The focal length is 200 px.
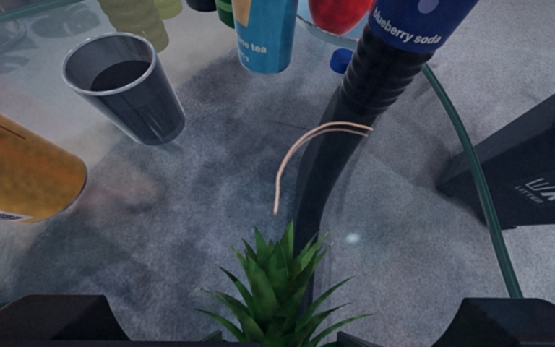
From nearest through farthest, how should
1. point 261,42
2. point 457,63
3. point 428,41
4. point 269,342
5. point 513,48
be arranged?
1. point 269,342
2. point 428,41
3. point 261,42
4. point 457,63
5. point 513,48

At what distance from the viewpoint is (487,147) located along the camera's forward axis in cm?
51.1

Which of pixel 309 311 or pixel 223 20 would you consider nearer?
pixel 309 311

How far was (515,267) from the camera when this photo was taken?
0.539m

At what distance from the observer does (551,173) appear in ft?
1.265

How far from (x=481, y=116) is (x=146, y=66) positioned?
1040 mm

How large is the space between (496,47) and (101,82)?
1.441 m

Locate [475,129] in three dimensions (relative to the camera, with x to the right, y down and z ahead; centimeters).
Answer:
(69.7, -15.4, 71.9)

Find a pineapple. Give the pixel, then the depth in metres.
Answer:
[274,276], 0.115 metres

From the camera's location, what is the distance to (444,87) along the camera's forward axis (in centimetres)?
79.6

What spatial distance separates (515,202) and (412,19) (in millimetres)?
603

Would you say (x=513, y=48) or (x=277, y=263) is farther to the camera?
(x=513, y=48)

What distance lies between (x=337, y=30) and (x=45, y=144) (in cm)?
30.3

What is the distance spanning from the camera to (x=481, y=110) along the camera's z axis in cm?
75.6

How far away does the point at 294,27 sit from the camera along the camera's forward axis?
21.3cm

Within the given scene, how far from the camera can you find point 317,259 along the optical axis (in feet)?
0.358

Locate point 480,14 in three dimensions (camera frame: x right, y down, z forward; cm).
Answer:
(101.5, -79.5, 101.7)

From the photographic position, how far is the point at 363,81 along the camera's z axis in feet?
0.618
